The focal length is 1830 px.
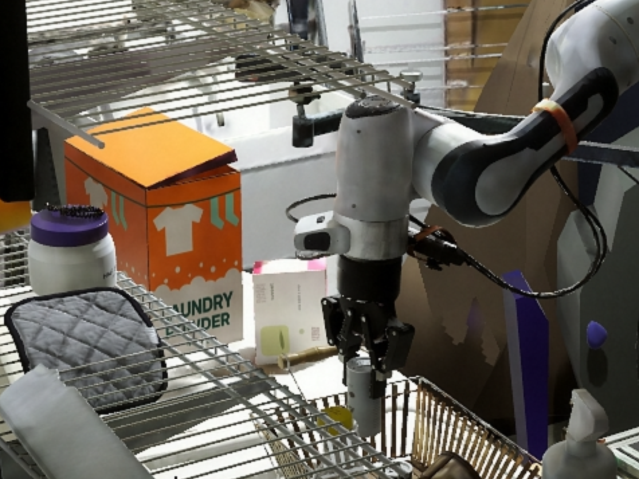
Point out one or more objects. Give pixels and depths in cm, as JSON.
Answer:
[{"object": "pot holder", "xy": [102, 333], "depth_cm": 197.9}]

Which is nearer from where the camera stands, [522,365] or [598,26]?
[598,26]

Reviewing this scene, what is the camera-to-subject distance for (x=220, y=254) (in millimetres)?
2718

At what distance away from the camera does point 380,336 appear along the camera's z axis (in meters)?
2.137

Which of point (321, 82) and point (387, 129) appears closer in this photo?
point (321, 82)

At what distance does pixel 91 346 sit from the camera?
77.16 inches

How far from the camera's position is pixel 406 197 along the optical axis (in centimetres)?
209.1

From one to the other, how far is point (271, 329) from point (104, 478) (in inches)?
41.02

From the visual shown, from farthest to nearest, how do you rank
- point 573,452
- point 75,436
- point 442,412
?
point 442,412 → point 573,452 → point 75,436

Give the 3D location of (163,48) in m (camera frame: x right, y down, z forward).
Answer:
(-0.145, -0.177, 1.698)

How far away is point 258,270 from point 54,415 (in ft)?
3.013

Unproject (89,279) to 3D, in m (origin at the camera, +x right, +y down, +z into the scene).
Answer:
(-0.264, 0.046, 2.100)

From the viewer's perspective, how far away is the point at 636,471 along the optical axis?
8.622 ft

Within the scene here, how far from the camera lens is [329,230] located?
208.5cm

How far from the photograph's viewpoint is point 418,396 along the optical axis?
95.47 inches

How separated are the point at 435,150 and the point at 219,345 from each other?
328 millimetres

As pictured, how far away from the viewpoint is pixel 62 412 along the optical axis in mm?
1771

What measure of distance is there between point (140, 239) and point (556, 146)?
80.3 centimetres
